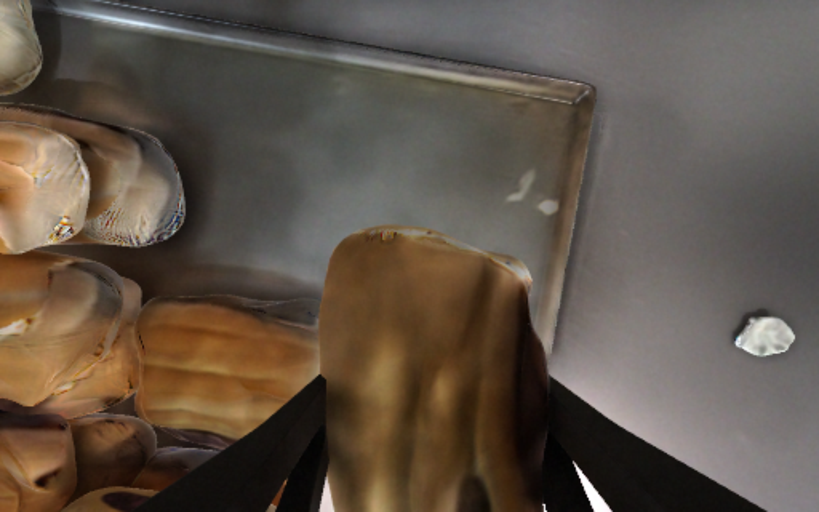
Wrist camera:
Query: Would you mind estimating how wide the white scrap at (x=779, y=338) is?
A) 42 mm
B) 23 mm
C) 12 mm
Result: B
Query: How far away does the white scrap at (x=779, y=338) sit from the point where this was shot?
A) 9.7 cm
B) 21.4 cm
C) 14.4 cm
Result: B
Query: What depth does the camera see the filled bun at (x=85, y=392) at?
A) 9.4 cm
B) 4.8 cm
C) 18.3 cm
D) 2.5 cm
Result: C
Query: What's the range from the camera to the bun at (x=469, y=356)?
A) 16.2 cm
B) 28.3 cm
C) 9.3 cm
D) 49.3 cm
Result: C
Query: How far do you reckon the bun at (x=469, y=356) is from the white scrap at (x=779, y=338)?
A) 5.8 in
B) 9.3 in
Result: B
